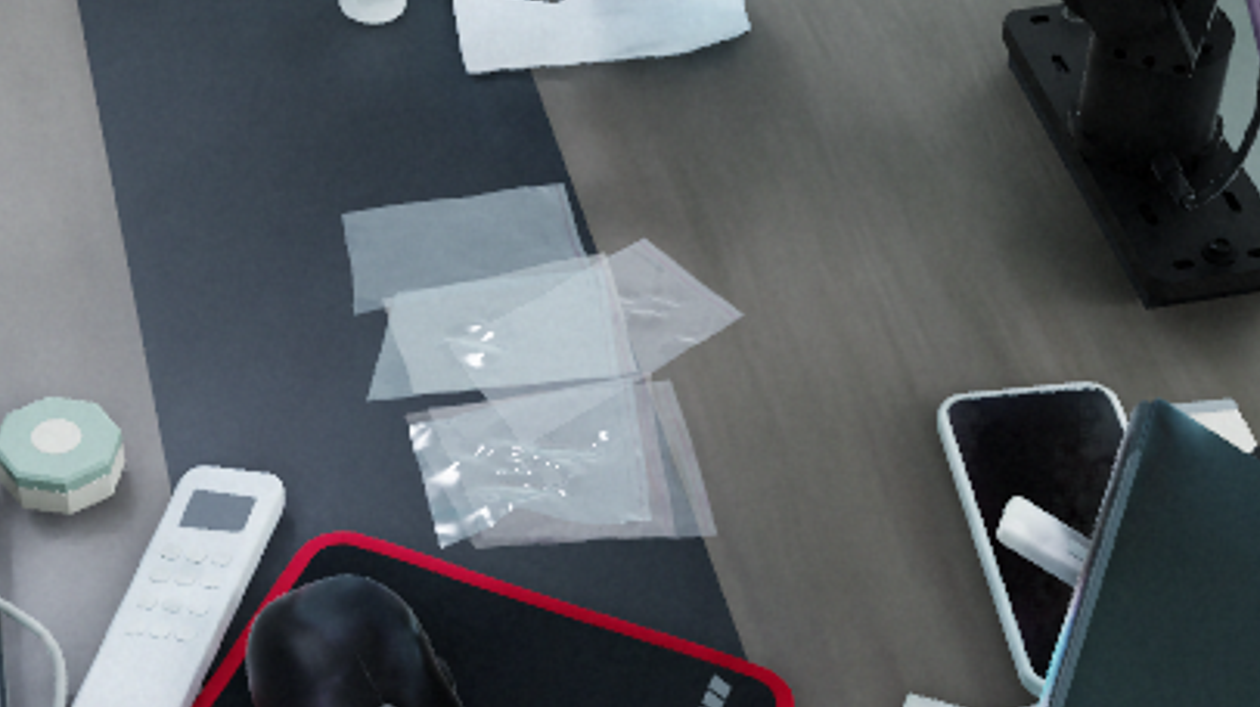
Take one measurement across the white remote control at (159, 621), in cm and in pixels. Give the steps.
True size ≈ 4.0 cm
Edge pixels: (121, 603), (216, 649)
Apparent size = √((216 - 121)² + (649 - 603)²) = 106 px
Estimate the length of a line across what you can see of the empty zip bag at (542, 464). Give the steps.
True size ≈ 8.8 cm
Edge pixels: (425, 484), (642, 448)
Apparent size = √((642 - 425)² + (484 - 448)²) = 220 px
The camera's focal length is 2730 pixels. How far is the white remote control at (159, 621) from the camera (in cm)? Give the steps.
Distance = focal length · true size / apparent size = 2730 · 4.0 / 106 = 103.0 cm
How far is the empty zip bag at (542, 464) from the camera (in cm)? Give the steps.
Distance = focal length · true size / apparent size = 2730 · 8.8 / 220 = 109.2 cm
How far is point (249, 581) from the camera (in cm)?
104.6
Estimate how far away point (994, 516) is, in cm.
108.2
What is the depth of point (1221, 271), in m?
1.18
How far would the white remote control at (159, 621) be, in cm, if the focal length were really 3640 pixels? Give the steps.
Distance = focal length · true size / apparent size = 3640 · 4.0 / 106 = 137.4 cm
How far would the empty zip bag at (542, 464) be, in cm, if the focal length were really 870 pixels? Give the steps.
Distance = focal length · true size / apparent size = 870 · 8.8 / 220 = 34.8 cm
